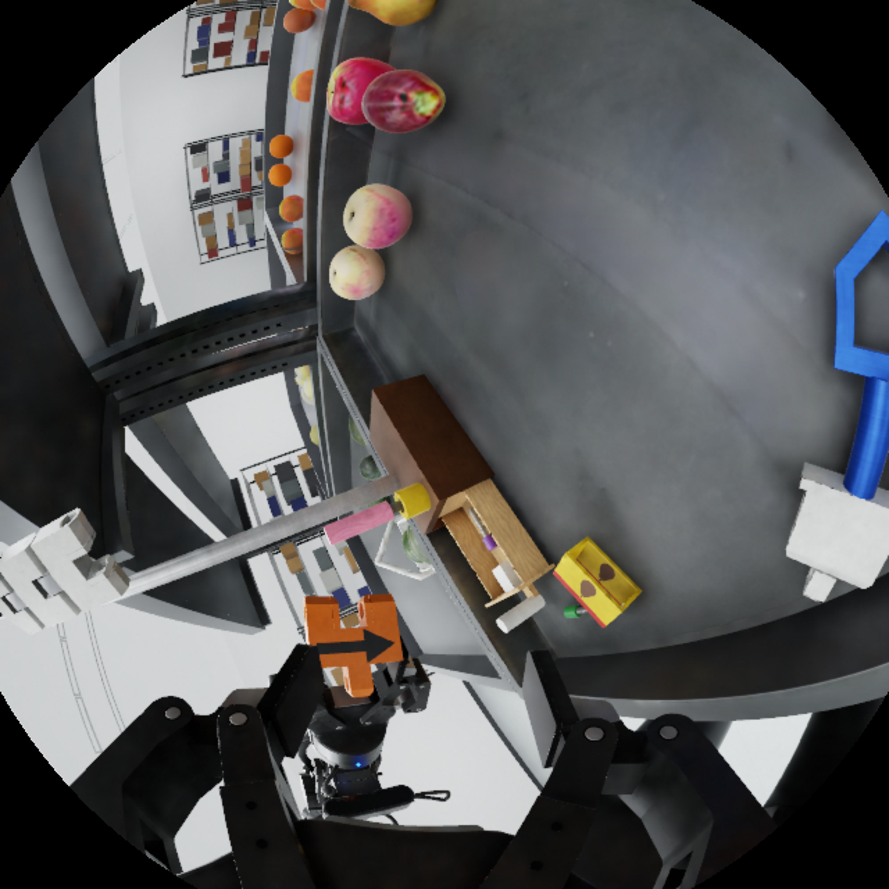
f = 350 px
Question: Where do I need to move, side to side and up and down, to be pointing at point (654, 514)?
Answer: 166 mm to the right and 18 mm up

Question: Determine the axial distance between the fingertips and the dark red apple at (382, 106).
Answer: 128 mm

Question: How far must the end effector travel sideways and vertically to aim directly at the dark red apple at (382, 106)?
Answer: 49 mm to the left and 384 mm up

